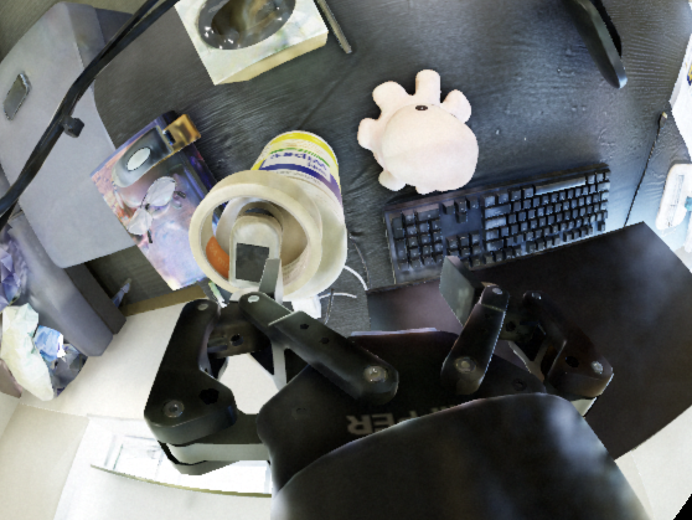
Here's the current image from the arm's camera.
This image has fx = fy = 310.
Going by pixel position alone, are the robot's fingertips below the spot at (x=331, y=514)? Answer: No.
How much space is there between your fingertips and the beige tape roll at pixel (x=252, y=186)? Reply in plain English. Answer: Straight-line range from the fingertips to the beige tape roll at pixel (x=252, y=186): 8.1cm.
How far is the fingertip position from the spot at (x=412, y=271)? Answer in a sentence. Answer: The spot at (x=412, y=271) is located 33.2cm from the end effector's fingertips.
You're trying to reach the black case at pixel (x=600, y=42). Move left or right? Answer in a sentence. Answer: With the gripper as reference, the black case at pixel (x=600, y=42) sits to the right.
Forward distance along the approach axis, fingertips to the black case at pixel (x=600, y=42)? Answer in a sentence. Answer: Counting only the direction the gripper points, the black case at pixel (x=600, y=42) is ahead of the jaw tips by 13.6cm.
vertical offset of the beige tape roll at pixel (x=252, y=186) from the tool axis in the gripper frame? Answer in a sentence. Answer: The TCP, moving up or down in gripper coordinates to center on the beige tape roll at pixel (x=252, y=186), needs to go 3.7cm up.
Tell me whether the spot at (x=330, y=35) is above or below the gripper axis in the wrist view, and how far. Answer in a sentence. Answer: In the tool frame, the up-or-down offset from the tool line to the spot at (x=330, y=35) is 19.4cm up.
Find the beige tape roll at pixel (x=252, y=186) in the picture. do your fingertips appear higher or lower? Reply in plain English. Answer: The fingertips are lower in the picture.
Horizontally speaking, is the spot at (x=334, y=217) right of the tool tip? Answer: No
